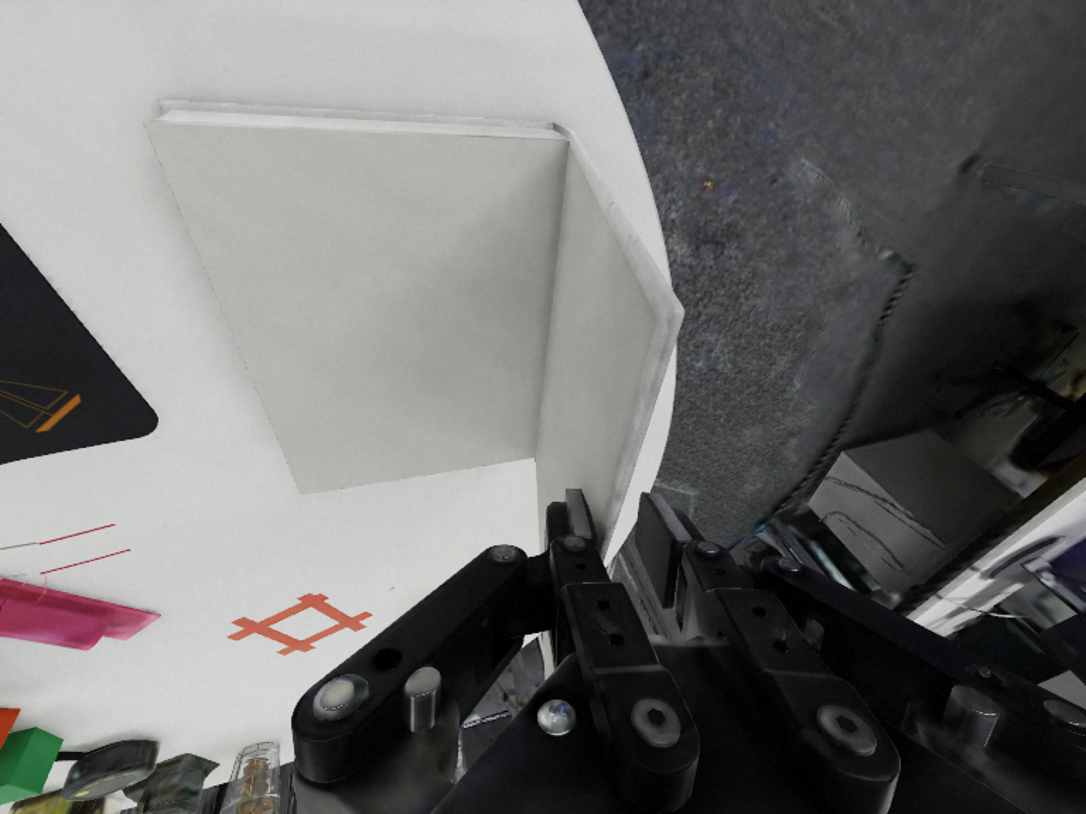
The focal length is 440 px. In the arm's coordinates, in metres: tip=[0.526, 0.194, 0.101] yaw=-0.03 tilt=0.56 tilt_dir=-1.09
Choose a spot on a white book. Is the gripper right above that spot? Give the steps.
White book: pixel (406, 296)
Where the gripper would land: (577, 449)
Gap right in the image ≈ -0.061 m
Gap up in the image ≈ 0.016 m
Image right, in the arm's axes = (cos(yaw), sin(yaw)) = (cos(-0.03), sin(-0.03)) = (1.000, -0.030)
Image up, in the arm's axes = (-sin(yaw), cos(yaw)) = (0.030, 1.000)
Move = gap right * image right + gap up * image up = -0.061 * (1.000, -0.030) + 0.016 * (0.030, 1.000) = (-0.061, 0.018) m
Goal = tip + move = (0.526, 0.194) + (-0.061, 0.018) = (0.465, 0.212) m
Distance to move = sqrt((-0.061)^2 + 0.018^2) = 0.064 m
Lined up (within 0.02 m)? 0.064 >= 0.02, so no
